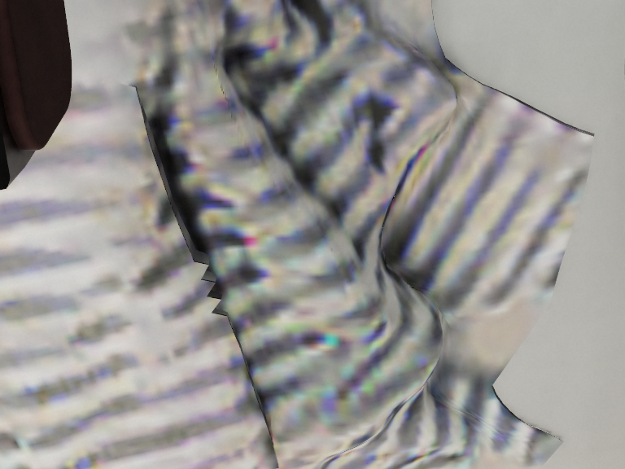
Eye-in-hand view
Seen from the camera, the point at (353, 376) lies at a depth of 257 mm.
The camera's distance to the point at (409, 326) comes out to 261 mm.
The range from the camera to the point at (415, 109) is 247 mm.
The point at (0, 381) has a depth from the camera of 244 mm.
